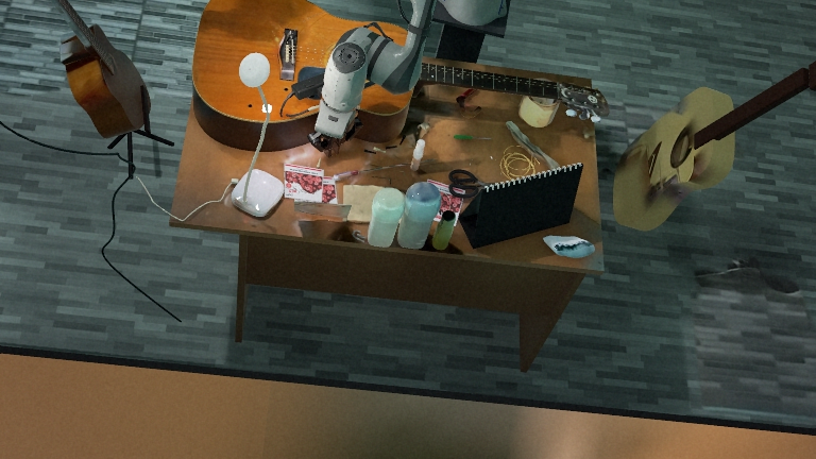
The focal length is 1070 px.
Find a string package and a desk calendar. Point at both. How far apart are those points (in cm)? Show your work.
String package: at (326, 208), depth ~ 231.1 cm
Desk calendar: at (520, 218), depth ~ 242.2 cm
Gap in the image plane ~ 42.9 cm
Depth gap = 242.2 - 231.1 = 11.1 cm
Total distance = sqrt(gap in the image plane**2 + depth gap**2) = sqrt(42.9**2 + 11.1**2) = 44.3 cm
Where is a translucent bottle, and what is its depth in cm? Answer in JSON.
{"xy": [391, 205], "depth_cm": 225.5}
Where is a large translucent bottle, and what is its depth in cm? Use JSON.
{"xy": [421, 218], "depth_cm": 228.2}
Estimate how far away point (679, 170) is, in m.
2.960
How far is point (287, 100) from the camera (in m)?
2.356
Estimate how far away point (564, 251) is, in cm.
243.7
